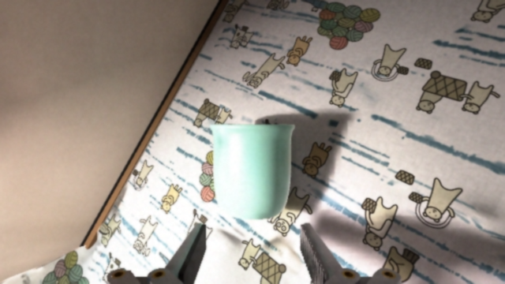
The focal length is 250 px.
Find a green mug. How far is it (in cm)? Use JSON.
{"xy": [241, 166], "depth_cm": 22.0}
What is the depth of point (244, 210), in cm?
22.5
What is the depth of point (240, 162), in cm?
22.0
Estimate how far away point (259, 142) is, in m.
0.217
